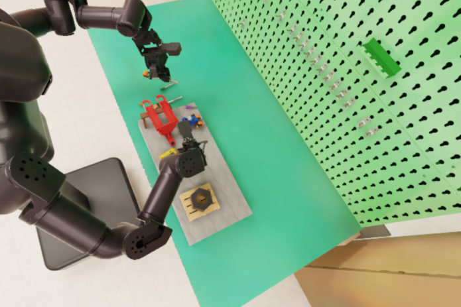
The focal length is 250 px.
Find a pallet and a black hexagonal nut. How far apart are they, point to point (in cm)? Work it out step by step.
Pallet: pixel (185, 205), depth ≈ 106.2 cm
Black hexagonal nut: pixel (201, 190), depth ≈ 105.2 cm
Offset across the image ≈ 9.4 cm
Depth offset = 106.2 - 105.2 = 1.0 cm
Total distance = √(offset across the image² + depth offset²) = √(9.4² + 1.0²) = 9.5 cm
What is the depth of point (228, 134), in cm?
136.5
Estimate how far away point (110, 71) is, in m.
1.420
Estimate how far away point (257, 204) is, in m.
1.232
